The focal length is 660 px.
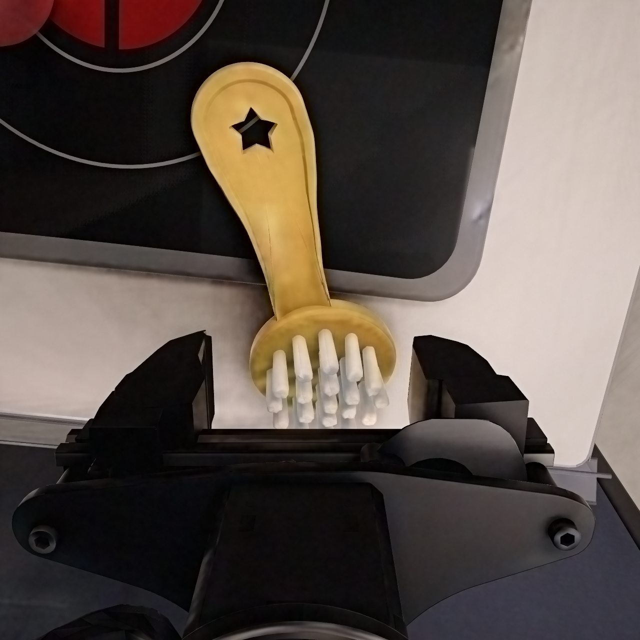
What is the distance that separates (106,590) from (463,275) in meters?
0.260

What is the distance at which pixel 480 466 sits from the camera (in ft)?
0.399

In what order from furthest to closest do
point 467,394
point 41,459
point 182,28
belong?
point 41,459
point 182,28
point 467,394

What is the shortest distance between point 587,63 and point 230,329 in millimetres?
120

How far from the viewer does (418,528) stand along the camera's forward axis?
0.114 m

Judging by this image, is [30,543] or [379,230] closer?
[30,543]

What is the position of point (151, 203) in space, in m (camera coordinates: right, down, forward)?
(-0.046, -0.032, 0.178)

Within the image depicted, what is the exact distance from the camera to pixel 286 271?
0.564 feet

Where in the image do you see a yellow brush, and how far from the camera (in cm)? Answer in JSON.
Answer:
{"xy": [356, 360], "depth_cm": 16.4}

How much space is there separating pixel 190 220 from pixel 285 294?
35 mm

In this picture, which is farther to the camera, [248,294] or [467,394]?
[248,294]

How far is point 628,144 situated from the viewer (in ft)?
0.576

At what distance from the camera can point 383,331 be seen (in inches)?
6.83

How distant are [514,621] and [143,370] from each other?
0.284 meters

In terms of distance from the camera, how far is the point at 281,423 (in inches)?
6.82

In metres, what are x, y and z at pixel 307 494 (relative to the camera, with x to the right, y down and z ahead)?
(-0.002, 0.029, 0.108)

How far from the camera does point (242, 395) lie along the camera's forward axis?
0.658 feet

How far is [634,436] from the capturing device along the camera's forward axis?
0.956 metres
